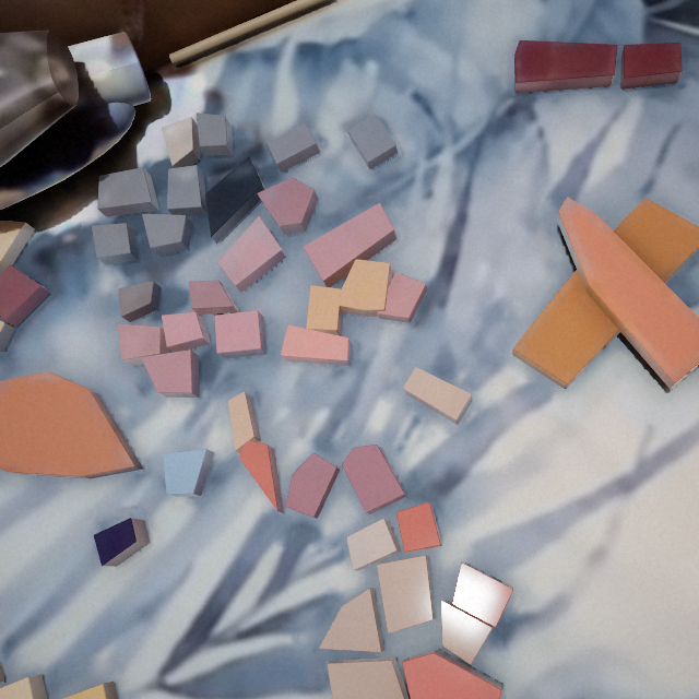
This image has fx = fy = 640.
gripper aperture needed for the dark red tile at column 553, row 67?
Answer: 14 mm
How far off is the dark red tile at column 553, row 67 from whoever took this picture?
Answer: 189 mm
how long is the dark red tile at column 553, row 67
Answer: 28 mm
Depth comparison between the salmon tile strip at column 662, row 334 and the orange tile at column 39, row 441: which is farther?
Answer: the orange tile
how far is it the dark red tile at column 553, row 67 to the orange tile at column 39, row 441
Answer: 185 mm
